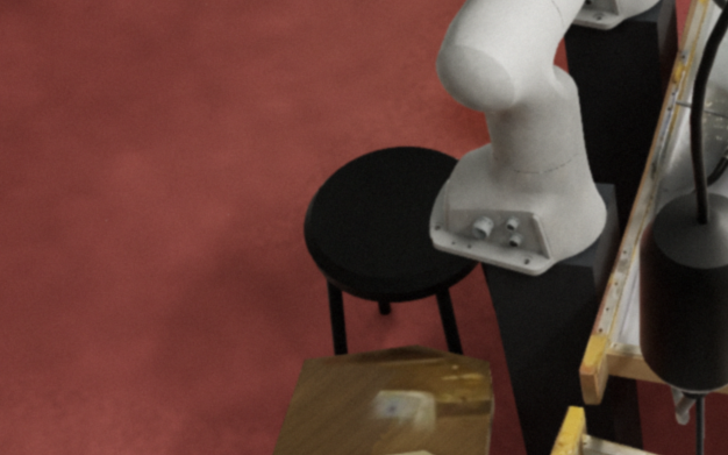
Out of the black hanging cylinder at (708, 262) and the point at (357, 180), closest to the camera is the black hanging cylinder at (708, 262).
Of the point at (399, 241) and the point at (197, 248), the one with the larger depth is the point at (197, 248).
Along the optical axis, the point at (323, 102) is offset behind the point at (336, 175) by 0.8 m.
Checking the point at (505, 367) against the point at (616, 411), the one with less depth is the point at (616, 411).
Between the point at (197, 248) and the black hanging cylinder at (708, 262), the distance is 2.1 m.
